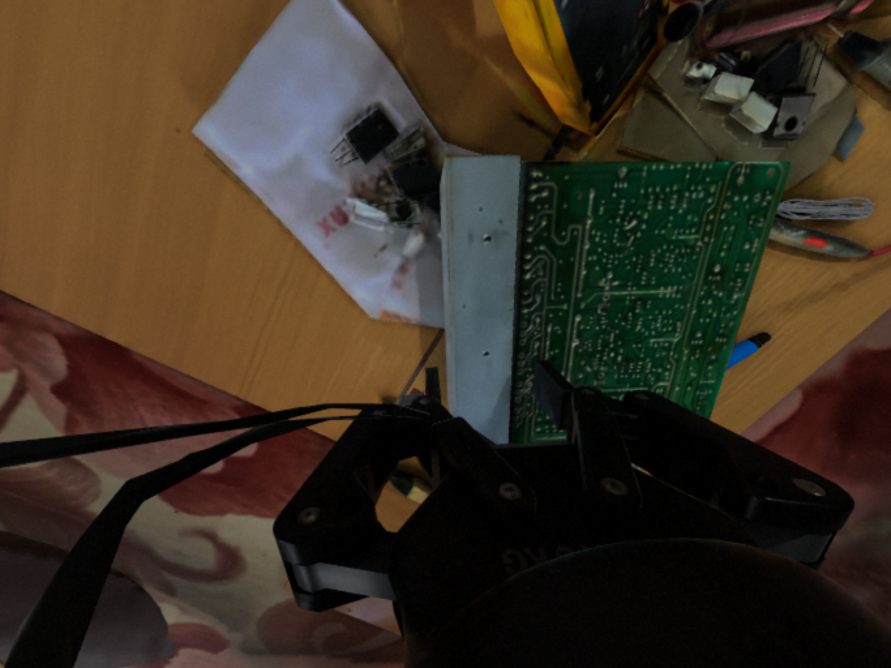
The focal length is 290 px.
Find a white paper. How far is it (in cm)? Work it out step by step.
Location: (311, 55)
Edge pixels: (292, 232), (421, 108)
Apparent size = √((421 − 292)² + (232 − 108)²) = 179 px
Actual size ≈ 13.6 cm
Depth = focal length × actual size / apparent size = 290 × 13.6 / 179 = 22.0 cm
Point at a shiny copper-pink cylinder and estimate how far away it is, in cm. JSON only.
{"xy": [737, 15], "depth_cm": 17.6}
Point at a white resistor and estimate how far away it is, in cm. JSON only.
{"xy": [759, 112], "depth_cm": 19.8}
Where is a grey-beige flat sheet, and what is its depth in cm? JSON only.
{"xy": [676, 123], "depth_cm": 21.0}
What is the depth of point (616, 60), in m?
0.175
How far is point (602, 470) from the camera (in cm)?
7.5
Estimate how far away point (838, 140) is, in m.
0.206
